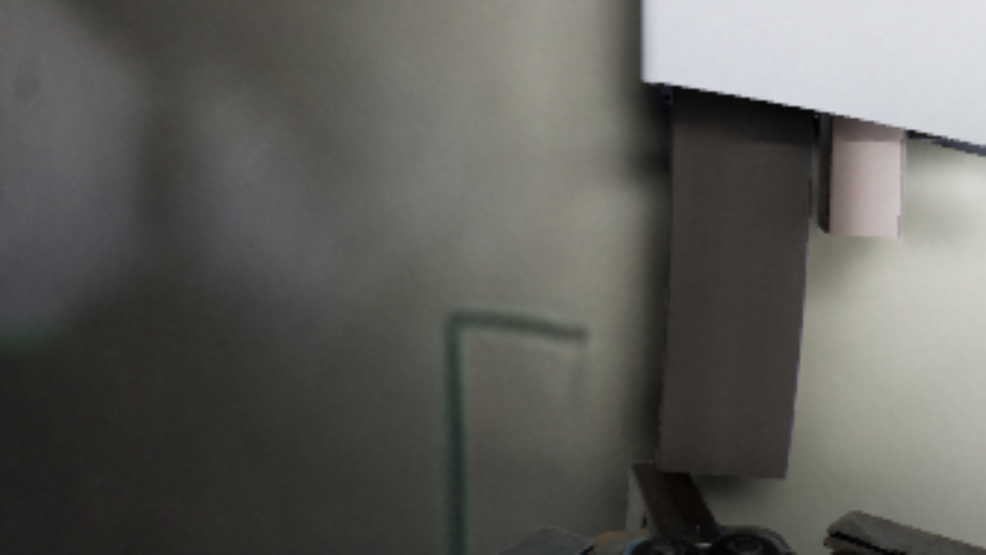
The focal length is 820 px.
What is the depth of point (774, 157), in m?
0.14
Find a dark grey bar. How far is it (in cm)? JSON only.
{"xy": [742, 429], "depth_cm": 14.6}
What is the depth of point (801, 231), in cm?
13.8
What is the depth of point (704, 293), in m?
0.14
